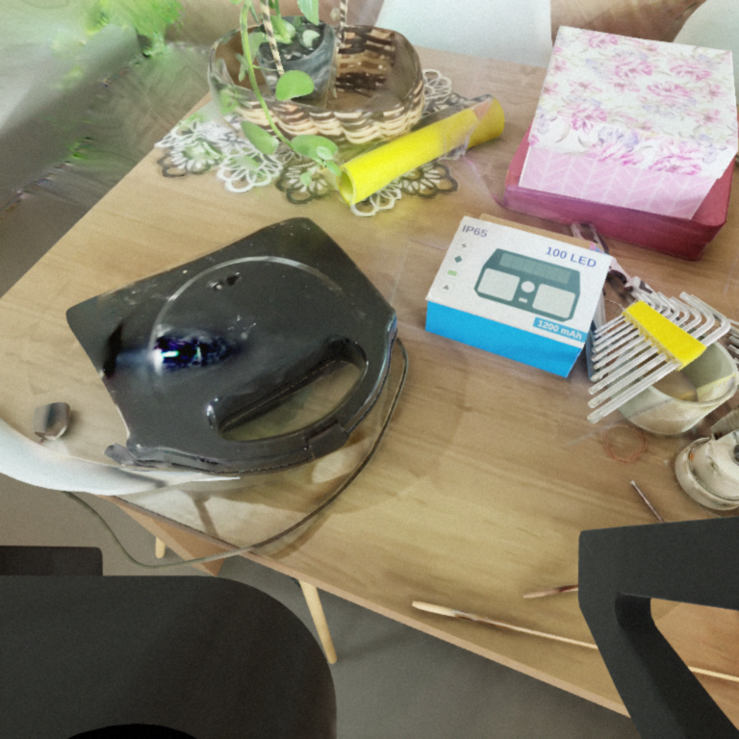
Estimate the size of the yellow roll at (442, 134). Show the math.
Actual size ≈ 23.6 cm
Endpoints: (336, 185), (501, 107)
Apparent size = √((501 - 336)² + (185 - 107)²) = 183 px
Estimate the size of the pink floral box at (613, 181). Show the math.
Actual size ≈ 17.5 cm
Endpoints: (524, 164), (703, 199)
Apparent size = √((703 - 524)² + (199 - 164)²) = 182 px
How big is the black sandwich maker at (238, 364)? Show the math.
Actual size ≈ 23.0 cm
Endpoints: (119, 413), (387, 303)
Apparent size = √((387 - 119)² + (413 - 303)²) = 290 px
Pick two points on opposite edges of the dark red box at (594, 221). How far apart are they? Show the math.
Actual size ≈ 21.9 cm
Endpoints: (503, 197), (702, 251)
Apparent size = √((702 - 503)² + (251 - 197)²) = 206 px
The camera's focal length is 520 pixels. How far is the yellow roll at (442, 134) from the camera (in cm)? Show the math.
Distance = focal length · actual size / apparent size = 520 · 23.6 / 183 = 67.1 cm
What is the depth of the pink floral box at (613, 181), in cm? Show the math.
Distance = focal length · actual size / apparent size = 520 · 17.5 / 182 = 50.0 cm
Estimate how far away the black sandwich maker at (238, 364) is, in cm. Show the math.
Distance = focal length · actual size / apparent size = 520 · 23.0 / 290 = 41.2 cm
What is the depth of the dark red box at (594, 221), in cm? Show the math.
Distance = focal length · actual size / apparent size = 520 · 21.9 / 206 = 55.3 cm
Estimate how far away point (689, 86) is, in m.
0.521
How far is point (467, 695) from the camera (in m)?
0.990
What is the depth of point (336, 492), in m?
0.427
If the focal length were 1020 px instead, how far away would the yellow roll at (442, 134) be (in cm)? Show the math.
Distance = focal length · actual size / apparent size = 1020 · 23.6 / 183 = 131.5 cm
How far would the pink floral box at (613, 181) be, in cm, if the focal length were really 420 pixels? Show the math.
Distance = focal length · actual size / apparent size = 420 · 17.5 / 182 = 40.4 cm
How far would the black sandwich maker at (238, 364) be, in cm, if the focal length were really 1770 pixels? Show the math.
Distance = focal length · actual size / apparent size = 1770 · 23.0 / 290 = 140.4 cm
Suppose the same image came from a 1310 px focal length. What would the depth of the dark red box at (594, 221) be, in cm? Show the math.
Distance = focal length · actual size / apparent size = 1310 · 21.9 / 206 = 139.3 cm
